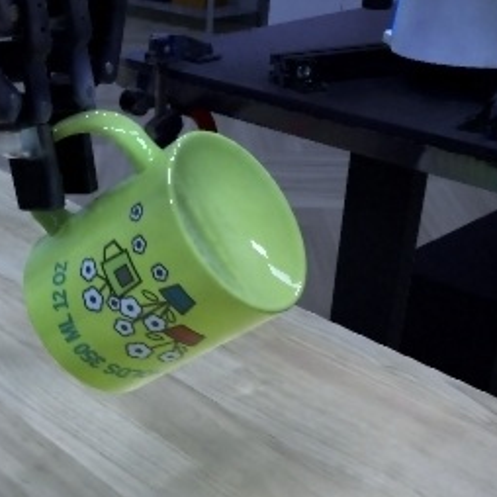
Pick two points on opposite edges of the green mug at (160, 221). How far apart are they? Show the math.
Physical size ~ 12.1 cm
Opposite edges: (23, 293), (265, 168)
Size in pixels = sqrt((265 - 23)**2 + (293 - 168)**2) = 272 px
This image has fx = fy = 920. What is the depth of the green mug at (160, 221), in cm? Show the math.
Distance from the camera = focal length * physical size / size in pixels = 920 * 12.1 / 272 = 40.9 cm
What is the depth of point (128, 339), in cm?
38.9
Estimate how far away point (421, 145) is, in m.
0.818
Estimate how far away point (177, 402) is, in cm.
56.1
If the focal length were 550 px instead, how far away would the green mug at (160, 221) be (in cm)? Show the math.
Distance from the camera = focal length * physical size / size in pixels = 550 * 12.1 / 272 = 24.5 cm
